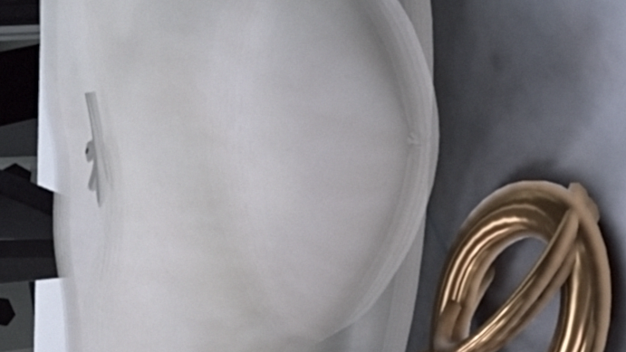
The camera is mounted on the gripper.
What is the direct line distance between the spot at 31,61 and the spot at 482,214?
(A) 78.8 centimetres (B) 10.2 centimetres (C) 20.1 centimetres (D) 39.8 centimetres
A
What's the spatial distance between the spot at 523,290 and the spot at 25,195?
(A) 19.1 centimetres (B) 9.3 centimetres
A
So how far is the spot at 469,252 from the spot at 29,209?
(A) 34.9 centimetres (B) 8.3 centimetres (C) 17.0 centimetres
C
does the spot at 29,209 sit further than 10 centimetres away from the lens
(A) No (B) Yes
B
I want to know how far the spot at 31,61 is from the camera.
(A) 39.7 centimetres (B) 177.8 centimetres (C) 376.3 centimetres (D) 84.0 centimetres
D
